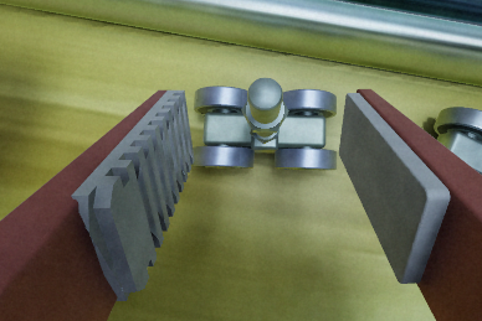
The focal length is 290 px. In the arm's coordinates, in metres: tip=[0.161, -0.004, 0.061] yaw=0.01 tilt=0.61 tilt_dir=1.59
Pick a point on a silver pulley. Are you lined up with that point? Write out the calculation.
Silver pulley: pixel (263, 120)
Spot straight below the gripper: (265, 154)
Gap right in the image ≈ -0.001 m
Gap up in the image ≈ 0.006 m
Image right, in the arm's axes = (cos(yaw), sin(yaw)) = (cos(0.01), sin(0.01)) = (1.000, 0.010)
Image up, in the arm's axes = (-sin(yaw), cos(yaw)) = (-0.010, 1.000)
Move = gap right × image right + gap up × image up = -0.001 × (1.000, 0.010) + 0.006 × (-0.010, 1.000) = (-0.001, 0.006) m
Target = tip + move = (0.161, -0.004) + (-0.001, 0.006) = (0.160, 0.002) m
Length of the move = √((-0.001)² + 0.006²) = 0.006 m
Lined up (within 0.02 m)? 0.006 < 0.02, so yes
